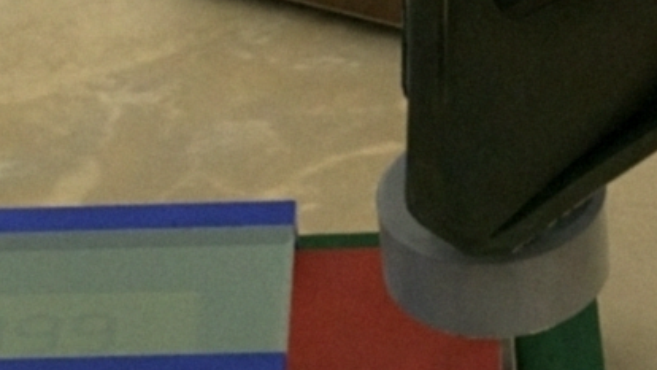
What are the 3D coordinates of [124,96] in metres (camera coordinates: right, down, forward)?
(-0.032, -0.014, 0.565)

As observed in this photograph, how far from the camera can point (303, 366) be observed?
0.438 meters

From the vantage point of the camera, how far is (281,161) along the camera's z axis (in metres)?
0.543

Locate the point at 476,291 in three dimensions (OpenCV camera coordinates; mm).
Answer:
(16, 12, 401)

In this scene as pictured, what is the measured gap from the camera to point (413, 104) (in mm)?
381

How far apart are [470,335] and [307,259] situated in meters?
0.060

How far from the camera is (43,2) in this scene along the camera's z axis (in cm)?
59.8

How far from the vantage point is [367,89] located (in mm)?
563

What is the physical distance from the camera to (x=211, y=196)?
53.4 centimetres

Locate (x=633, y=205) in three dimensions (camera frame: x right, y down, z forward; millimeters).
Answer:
(44, 3, 525)

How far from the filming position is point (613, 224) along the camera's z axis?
0.520 m

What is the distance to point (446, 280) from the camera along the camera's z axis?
0.401 meters

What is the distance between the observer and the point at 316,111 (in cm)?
55.7

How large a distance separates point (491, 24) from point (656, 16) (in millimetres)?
17
